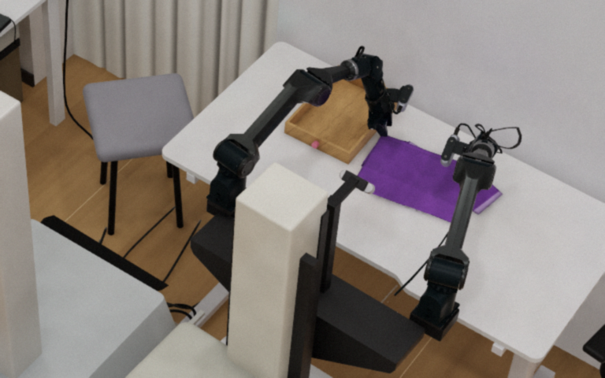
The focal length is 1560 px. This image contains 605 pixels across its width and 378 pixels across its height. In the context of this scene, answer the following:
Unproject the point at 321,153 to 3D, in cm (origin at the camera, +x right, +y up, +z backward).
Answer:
(5.2, 10.0, -435.0)

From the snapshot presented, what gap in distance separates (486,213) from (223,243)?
778 millimetres

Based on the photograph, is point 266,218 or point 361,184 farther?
point 361,184

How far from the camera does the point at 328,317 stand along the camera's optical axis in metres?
3.766

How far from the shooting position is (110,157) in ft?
15.535

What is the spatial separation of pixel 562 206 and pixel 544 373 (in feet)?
2.294

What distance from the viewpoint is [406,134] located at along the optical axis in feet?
14.515

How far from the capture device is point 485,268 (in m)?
4.103

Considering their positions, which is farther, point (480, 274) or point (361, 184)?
point (480, 274)

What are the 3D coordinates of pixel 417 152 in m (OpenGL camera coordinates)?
(0.320, 0.102, -4.364)

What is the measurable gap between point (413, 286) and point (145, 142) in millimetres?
1112

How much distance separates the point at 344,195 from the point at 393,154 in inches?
29.74

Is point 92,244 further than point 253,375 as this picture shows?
Yes

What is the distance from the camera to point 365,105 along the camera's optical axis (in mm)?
4487

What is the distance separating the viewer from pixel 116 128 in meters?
4.781

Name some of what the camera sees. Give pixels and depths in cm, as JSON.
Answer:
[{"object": "stool", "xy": [136, 120], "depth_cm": 481.2}]

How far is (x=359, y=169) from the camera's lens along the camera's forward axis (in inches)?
169.95

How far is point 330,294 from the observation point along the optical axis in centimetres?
381.7
